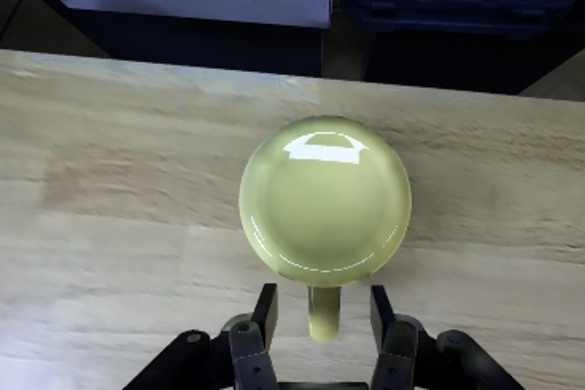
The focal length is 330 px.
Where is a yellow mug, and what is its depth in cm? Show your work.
Location: (323, 225)
Edges: (278, 129), (372, 273)
Span in the image = √((372 - 278)² + (273 - 129)²) = 172 px
True span ≈ 8.2 cm
Depth = focal length · true span / span in the image = 330 · 8.2 / 172 = 15.7 cm
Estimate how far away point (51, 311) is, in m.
0.234
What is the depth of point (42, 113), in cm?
25.2
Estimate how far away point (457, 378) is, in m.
0.126
